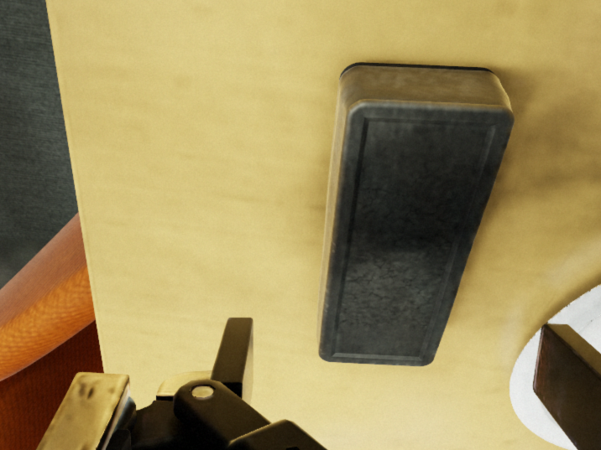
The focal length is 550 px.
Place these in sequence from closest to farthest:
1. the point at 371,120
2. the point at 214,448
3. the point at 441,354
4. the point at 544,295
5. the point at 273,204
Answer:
the point at 214,448
the point at 371,120
the point at 273,204
the point at 544,295
the point at 441,354

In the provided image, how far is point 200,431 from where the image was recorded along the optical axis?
102mm

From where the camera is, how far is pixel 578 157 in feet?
0.67

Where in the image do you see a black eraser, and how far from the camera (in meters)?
(393,281), 0.210 meters

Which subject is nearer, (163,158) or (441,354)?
(163,158)

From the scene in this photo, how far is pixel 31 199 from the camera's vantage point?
3.862ft

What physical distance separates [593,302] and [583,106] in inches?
3.43

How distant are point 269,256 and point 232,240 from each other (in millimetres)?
17

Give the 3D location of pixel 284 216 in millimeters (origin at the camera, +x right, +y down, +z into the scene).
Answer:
(-6, -3, 224)

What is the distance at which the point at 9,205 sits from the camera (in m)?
1.19

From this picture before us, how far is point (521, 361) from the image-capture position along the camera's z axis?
26.2 centimetres

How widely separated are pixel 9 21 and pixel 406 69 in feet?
3.16

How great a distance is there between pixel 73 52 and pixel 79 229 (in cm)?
36.3

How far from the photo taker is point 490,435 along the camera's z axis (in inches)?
12.99

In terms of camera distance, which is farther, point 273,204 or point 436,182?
point 273,204

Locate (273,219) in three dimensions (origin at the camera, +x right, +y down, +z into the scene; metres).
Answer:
(-0.011, -0.002, 0.225)

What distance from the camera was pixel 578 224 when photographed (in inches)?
8.79

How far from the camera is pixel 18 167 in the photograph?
1.12m
